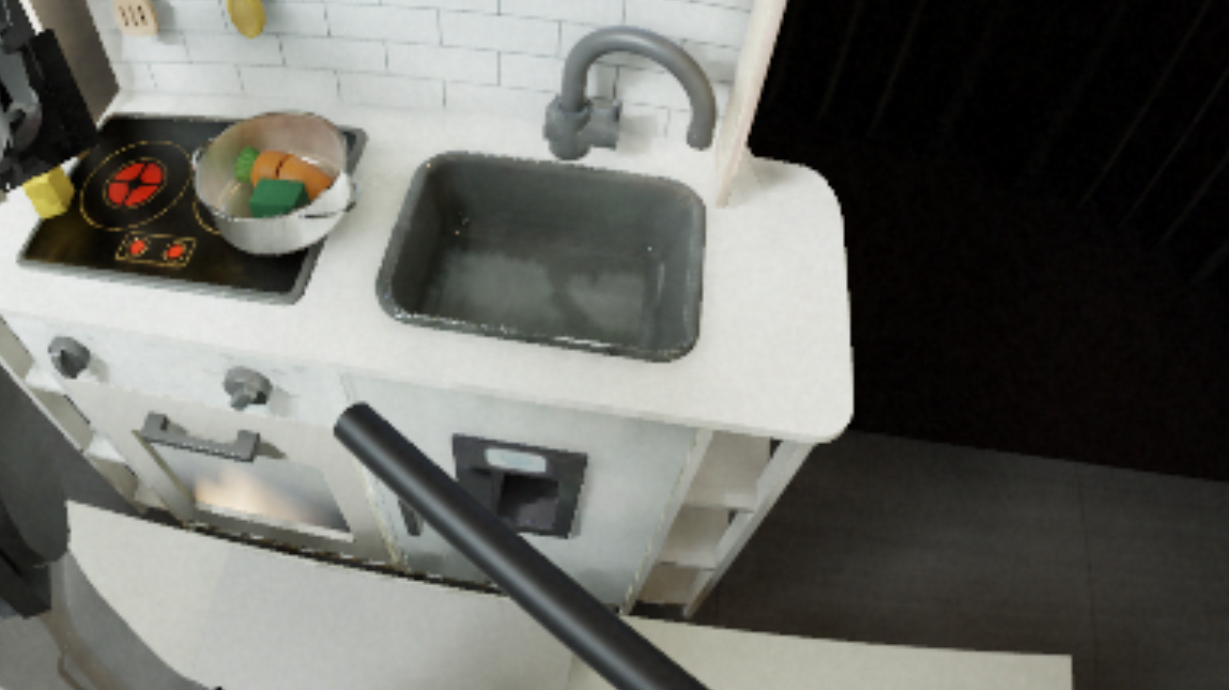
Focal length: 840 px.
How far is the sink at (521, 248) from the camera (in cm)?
64.3
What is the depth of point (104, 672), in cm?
29.6
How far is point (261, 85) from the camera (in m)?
0.72
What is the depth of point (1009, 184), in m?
1.47
